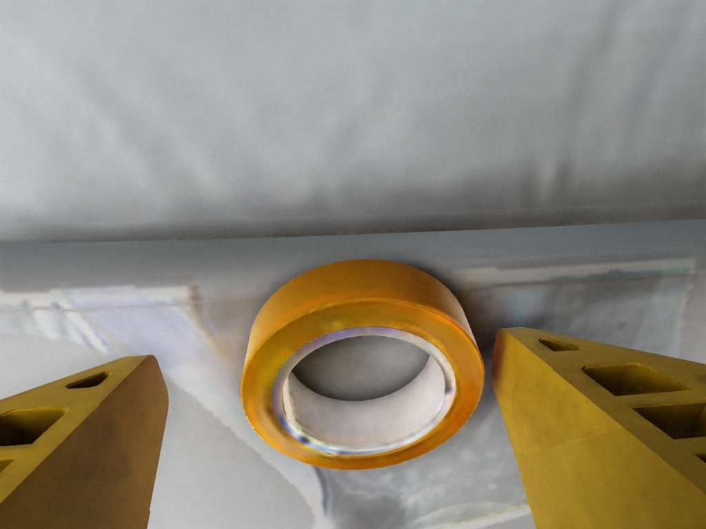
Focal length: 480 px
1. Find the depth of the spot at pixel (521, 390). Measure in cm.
Around 8.9 cm.
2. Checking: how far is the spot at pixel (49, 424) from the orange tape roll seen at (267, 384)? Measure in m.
Around 0.035 m.
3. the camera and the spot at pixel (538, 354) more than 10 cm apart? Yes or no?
No.
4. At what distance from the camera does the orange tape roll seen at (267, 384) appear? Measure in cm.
Around 9.1 cm.
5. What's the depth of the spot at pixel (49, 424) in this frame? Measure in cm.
Around 7.4 cm.
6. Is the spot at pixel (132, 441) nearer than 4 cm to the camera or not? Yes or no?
No.
